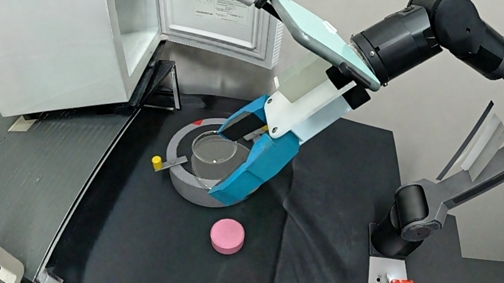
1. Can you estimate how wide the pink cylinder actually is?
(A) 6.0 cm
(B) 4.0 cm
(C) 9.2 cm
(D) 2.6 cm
(A)
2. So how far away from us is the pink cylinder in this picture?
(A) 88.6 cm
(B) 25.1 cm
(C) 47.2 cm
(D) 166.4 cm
(C)
